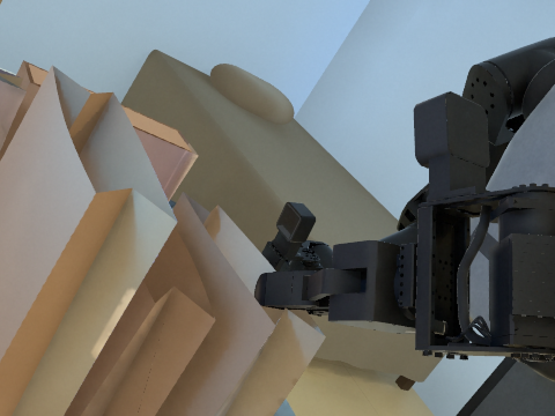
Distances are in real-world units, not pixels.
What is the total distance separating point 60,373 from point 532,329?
313mm

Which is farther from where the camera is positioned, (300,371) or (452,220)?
(300,371)

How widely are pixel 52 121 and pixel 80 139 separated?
10.2cm

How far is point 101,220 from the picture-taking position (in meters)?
0.45

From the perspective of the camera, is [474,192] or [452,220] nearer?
[474,192]

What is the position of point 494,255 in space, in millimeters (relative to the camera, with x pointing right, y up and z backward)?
(131, -29, -437)

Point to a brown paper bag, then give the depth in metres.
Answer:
(75, 155), 0.461 metres

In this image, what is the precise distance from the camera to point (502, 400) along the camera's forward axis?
1047 millimetres

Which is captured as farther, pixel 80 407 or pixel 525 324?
pixel 80 407

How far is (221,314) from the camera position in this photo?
55.9cm

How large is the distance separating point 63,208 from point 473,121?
281mm

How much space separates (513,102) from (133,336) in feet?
2.15

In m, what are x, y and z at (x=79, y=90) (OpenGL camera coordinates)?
(-0.164, 0.097, -0.581)

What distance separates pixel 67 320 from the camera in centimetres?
48.4

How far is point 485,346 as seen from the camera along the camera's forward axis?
433mm

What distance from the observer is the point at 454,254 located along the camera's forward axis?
490mm

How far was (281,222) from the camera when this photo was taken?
1.04 meters

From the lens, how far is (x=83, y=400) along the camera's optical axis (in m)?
0.52
